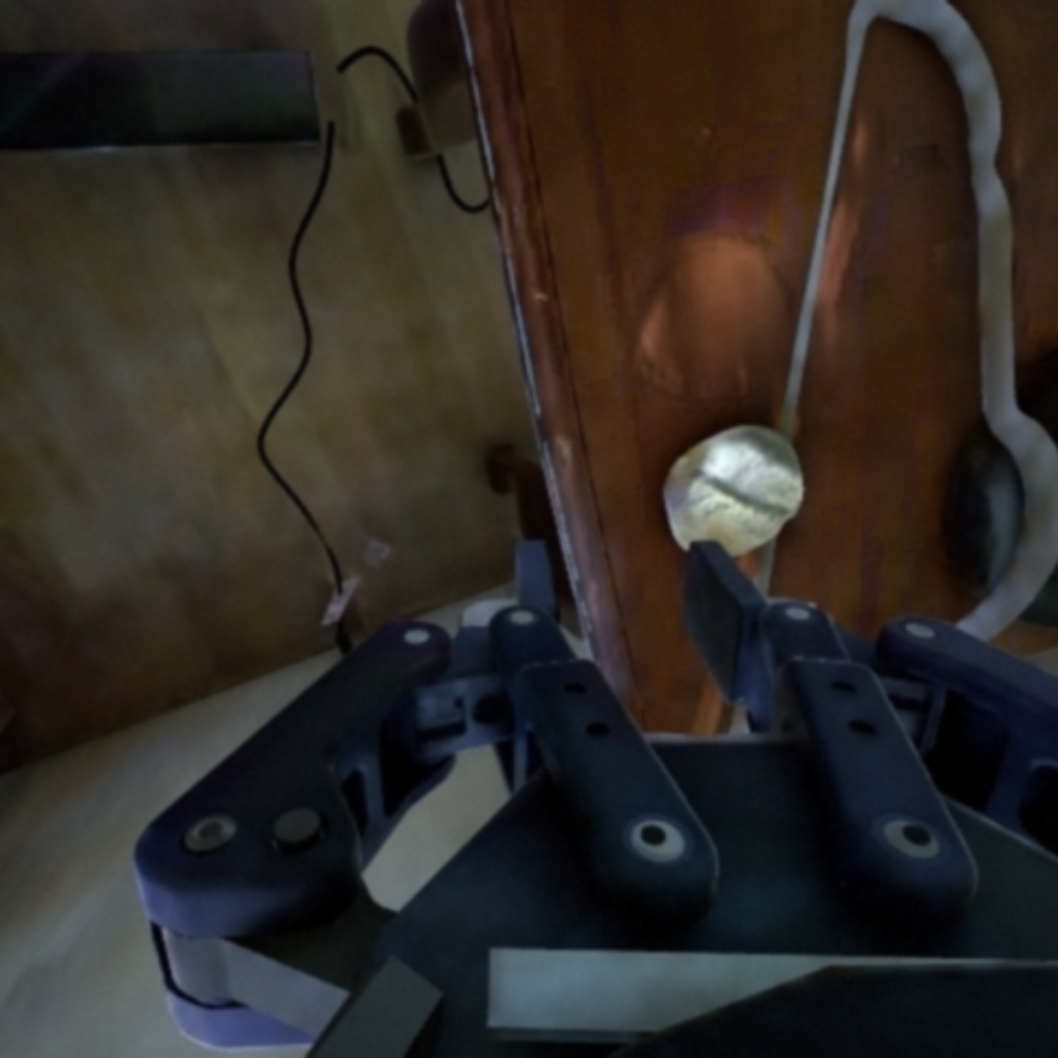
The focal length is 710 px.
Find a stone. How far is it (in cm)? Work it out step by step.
Location: (717, 472)
Edges: (670, 524), (797, 460)
Span in pixels = sqrt((797 - 670)**2 + (524 - 460)**2) = 142 px
True span ~ 5.9 cm
Distance = focal length * true span / span in pixels = 710 * 5.9 / 142 = 29.5 cm
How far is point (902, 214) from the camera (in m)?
0.30
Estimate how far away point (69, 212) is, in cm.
67.9
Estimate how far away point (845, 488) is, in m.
0.34
